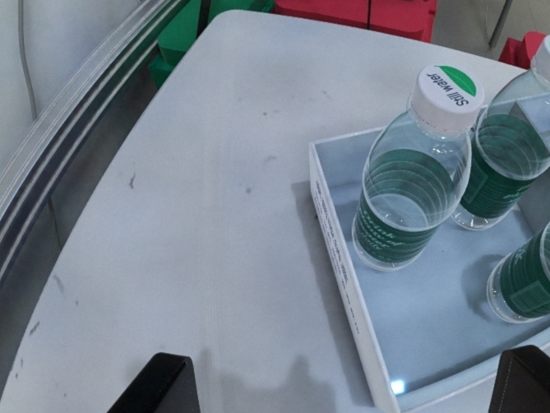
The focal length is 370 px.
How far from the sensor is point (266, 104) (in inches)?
15.42

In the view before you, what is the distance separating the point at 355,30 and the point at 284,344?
39.0 centimetres

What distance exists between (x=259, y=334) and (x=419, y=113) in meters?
0.215

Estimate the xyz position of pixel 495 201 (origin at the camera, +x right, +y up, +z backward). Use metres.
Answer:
(0.165, -0.001, -0.243)

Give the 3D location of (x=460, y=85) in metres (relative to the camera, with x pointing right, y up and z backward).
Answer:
(0.080, 0.050, -0.137)

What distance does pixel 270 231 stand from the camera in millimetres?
325

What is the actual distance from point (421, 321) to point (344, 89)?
0.259 m

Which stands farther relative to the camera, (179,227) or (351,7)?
(351,7)

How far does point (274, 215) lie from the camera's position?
0.332m

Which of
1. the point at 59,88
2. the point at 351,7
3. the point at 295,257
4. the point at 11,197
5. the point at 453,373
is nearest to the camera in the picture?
the point at 453,373

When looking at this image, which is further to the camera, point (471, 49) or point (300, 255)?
point (471, 49)

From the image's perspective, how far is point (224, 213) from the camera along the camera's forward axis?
0.338 meters

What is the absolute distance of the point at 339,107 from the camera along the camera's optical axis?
1.248 ft

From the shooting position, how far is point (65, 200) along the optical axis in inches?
22.63

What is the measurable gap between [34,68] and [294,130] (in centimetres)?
38.9

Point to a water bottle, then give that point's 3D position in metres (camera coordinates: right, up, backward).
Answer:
(389, 216), at (0.064, -0.007, -0.200)

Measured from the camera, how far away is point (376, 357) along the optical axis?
20.0cm

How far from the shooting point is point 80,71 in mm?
486
